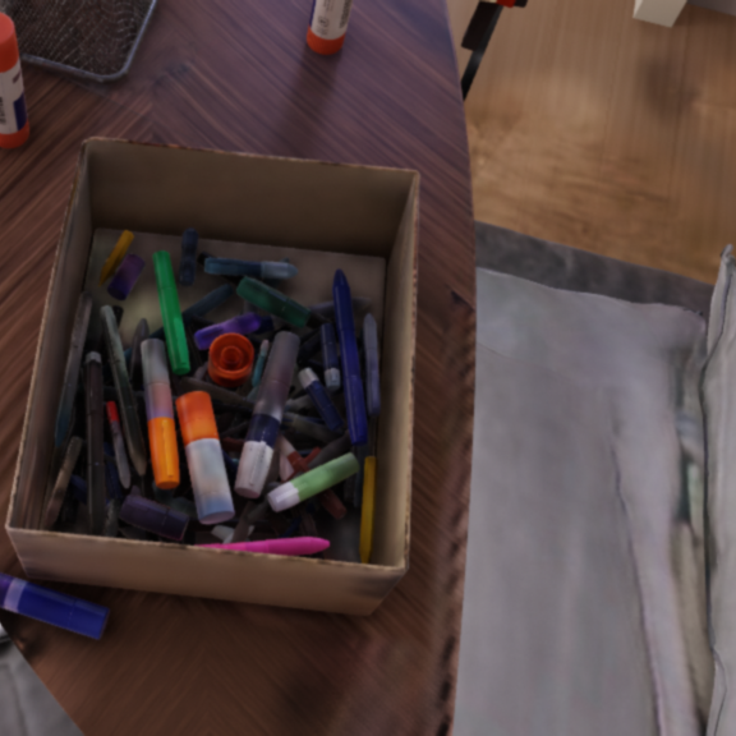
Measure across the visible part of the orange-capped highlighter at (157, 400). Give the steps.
Real span ≈ 9.0 cm
Edges: (151, 338), (168, 489)
Span in the image = √((168 - 151)² + (489 - 338)²) = 152 px
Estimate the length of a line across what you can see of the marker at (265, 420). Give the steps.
Real span ≈ 10.2 cm
Edges: (245, 496), (290, 332)
Span in the image = √((290 - 245)² + (496 - 332)²) = 170 px
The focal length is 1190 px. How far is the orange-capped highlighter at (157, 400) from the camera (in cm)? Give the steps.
Distance from the camera = focal length × real span / span in the image = 1190 × 9.0 / 152 = 70.5 cm
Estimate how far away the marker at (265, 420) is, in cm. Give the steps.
Distance from the camera = focal length × real span / span in the image = 1190 × 10.2 / 170 = 71.4 cm
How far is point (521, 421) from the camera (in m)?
1.150
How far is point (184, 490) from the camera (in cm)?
67.2
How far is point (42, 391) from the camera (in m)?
0.645
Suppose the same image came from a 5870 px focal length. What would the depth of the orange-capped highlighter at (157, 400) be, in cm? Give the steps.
Distance from the camera = focal length × real span / span in the image = 5870 × 9.0 / 152 = 347.6 cm
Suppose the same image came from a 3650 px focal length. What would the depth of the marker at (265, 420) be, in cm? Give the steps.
Distance from the camera = focal length × real span / span in the image = 3650 × 10.2 / 170 = 219.0 cm
